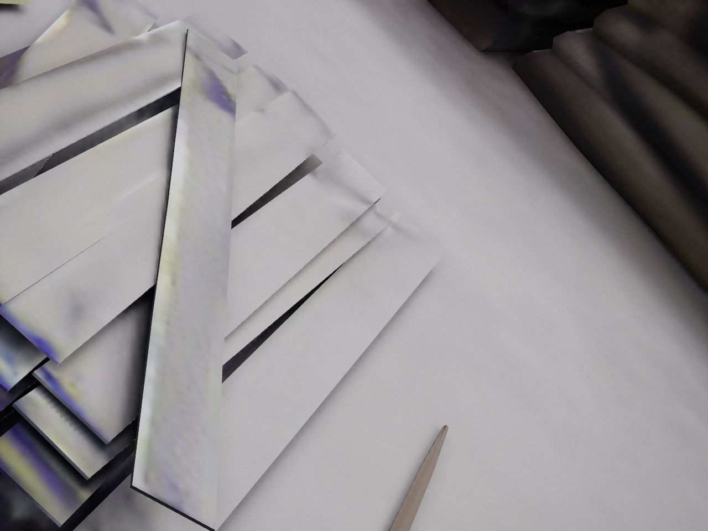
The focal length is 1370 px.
(1) Camera distance of the long flat strip at (176, 442)?
Solution: ~40.2 cm
(2) Taking depth into account, what's the distance between the long flat strip at (176, 442) and the surface at (191, 191)?
Solution: ~13.9 cm
(3) In this image, which is closer: the surface at (509, 477) or the surface at (313, 525)?
Solution: the surface at (313, 525)
(4) Judging from the image, how far is the surface at (313, 525) from the surface at (134, 113)?
Solution: ~19.5 cm
